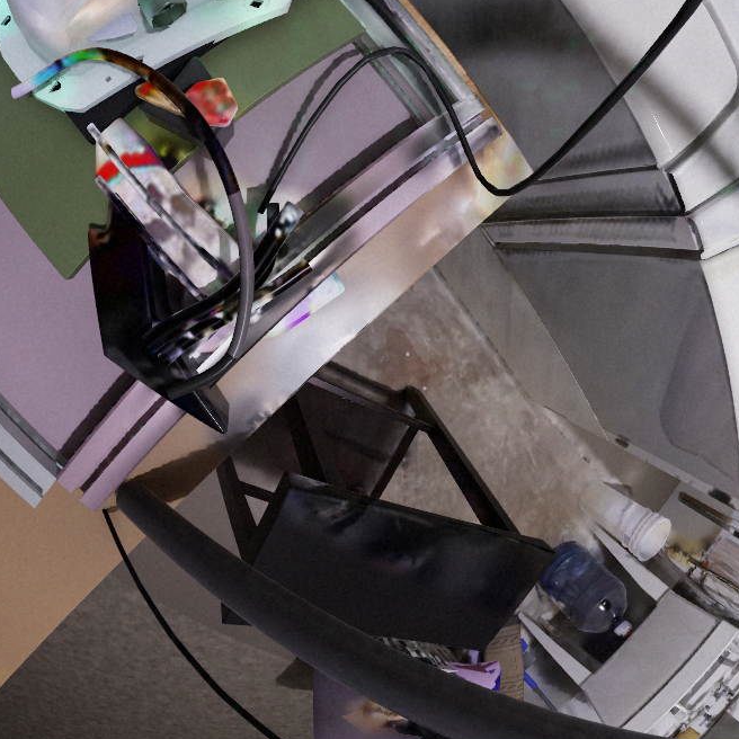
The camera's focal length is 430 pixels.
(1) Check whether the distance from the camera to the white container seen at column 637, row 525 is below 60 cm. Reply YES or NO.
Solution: NO.
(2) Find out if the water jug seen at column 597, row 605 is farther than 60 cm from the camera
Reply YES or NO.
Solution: YES.
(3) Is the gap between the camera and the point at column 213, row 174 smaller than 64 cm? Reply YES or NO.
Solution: YES.
